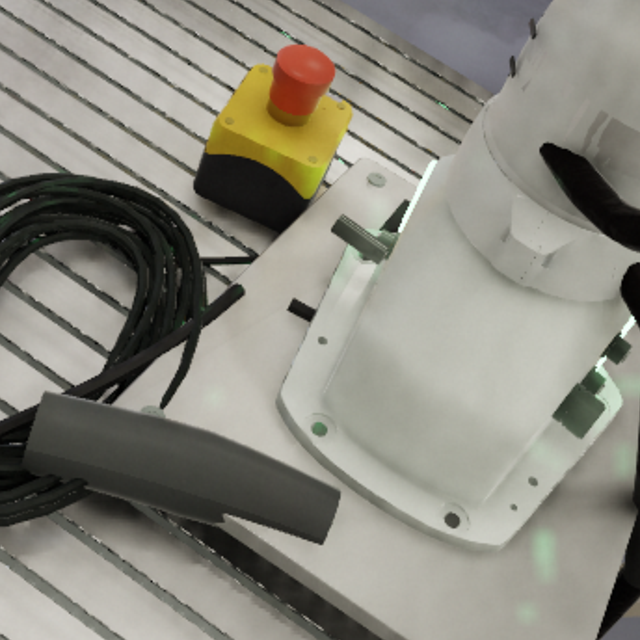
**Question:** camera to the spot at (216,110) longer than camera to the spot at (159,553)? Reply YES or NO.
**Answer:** YES

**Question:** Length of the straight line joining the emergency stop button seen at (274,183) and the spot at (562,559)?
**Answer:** 27 cm

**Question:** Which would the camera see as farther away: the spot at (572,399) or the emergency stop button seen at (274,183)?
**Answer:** the emergency stop button seen at (274,183)

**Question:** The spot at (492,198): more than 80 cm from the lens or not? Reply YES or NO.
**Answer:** NO

